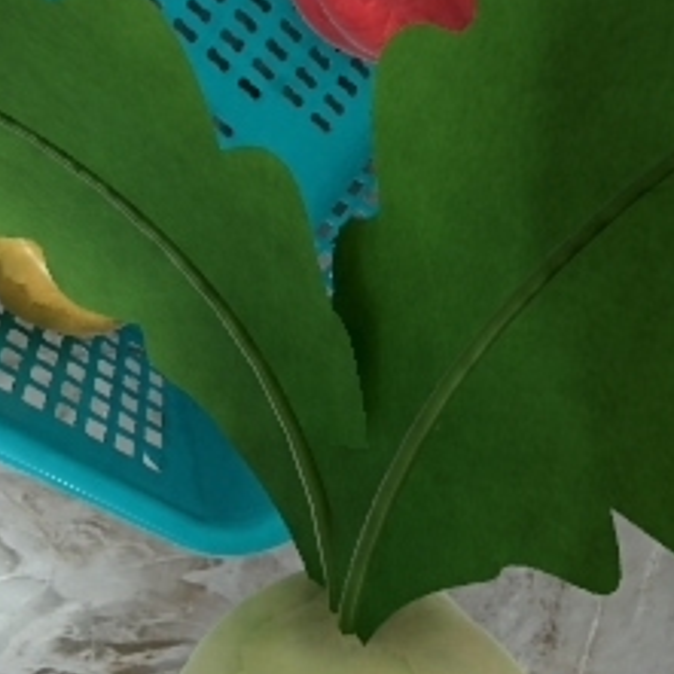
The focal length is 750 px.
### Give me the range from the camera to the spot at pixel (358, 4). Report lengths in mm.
It's roughly 258 millimeters from the lens.

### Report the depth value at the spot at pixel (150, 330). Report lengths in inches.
It's roughly 3.5 inches from the lens.

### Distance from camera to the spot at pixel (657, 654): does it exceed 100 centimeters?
no

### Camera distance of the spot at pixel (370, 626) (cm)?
Close to 6.5 centimeters.

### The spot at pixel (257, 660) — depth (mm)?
Estimated at 66 millimeters.

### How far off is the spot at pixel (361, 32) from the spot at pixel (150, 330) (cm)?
Estimated: 20.7 centimeters.

